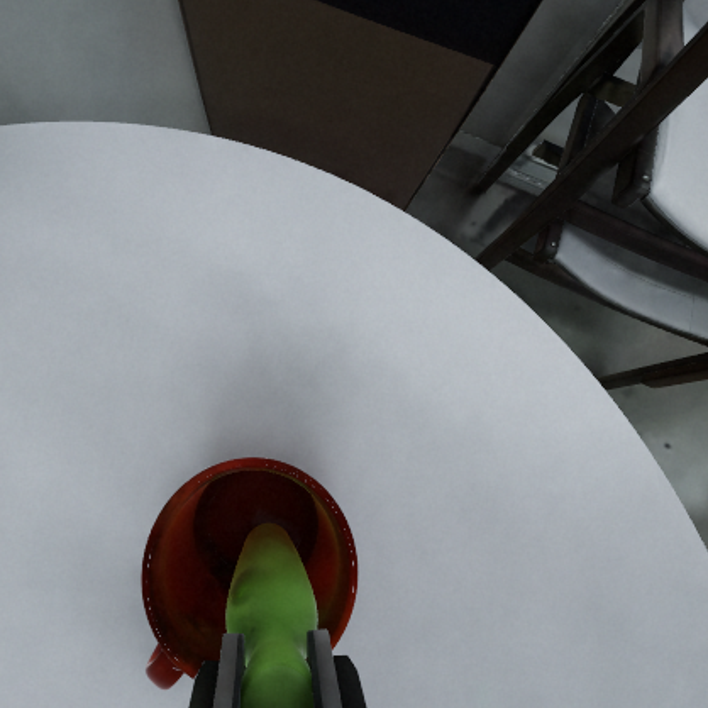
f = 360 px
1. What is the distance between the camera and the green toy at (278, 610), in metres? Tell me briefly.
The depth is 0.117 m.
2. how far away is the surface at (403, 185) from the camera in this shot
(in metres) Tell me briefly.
Somewhere near 0.852 m.
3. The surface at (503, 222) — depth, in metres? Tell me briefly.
About 1.218 m from the camera.
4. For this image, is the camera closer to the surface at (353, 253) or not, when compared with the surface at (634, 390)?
Yes.
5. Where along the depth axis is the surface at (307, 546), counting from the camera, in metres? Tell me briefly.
The camera is 0.220 m from the surface at (307, 546).
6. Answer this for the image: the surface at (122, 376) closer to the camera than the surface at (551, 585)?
Yes.
